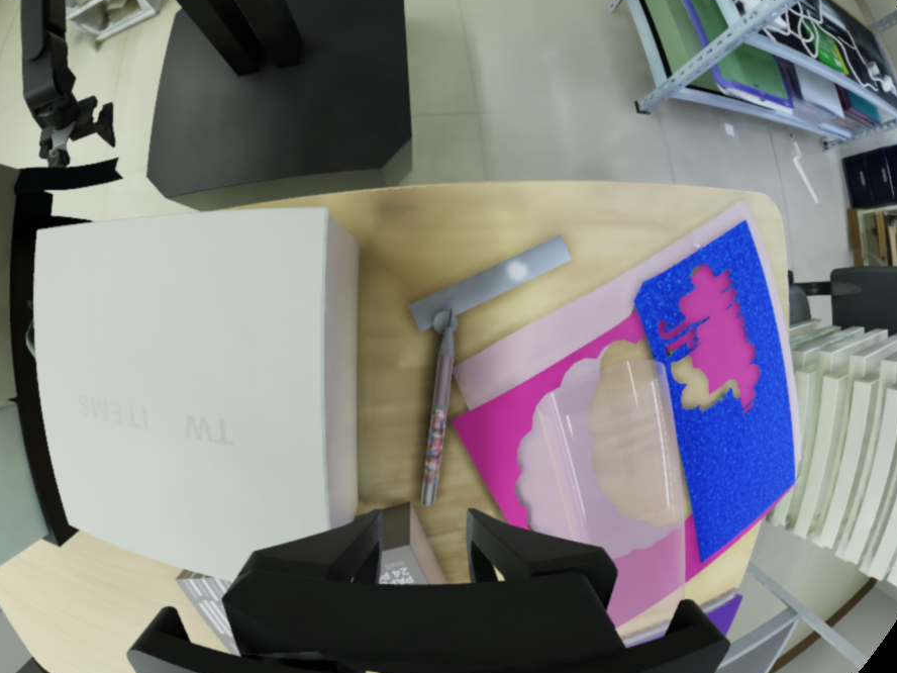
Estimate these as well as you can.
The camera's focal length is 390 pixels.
**fingers -> the grey strip near column 519, row 270: lateral, vertical, depth?**
66 millimetres right, 104 millimetres up and 126 millimetres forward to get there.

**Where does the magenta card sheet near column 500, row 438 sit, left or right, with respect to the gripper?**
Looks like right.

**Which is nearer the fingertip pads, the blue glitter sheet near column 721, row 482 or the white box near column 199, row 446?**
closer: the white box

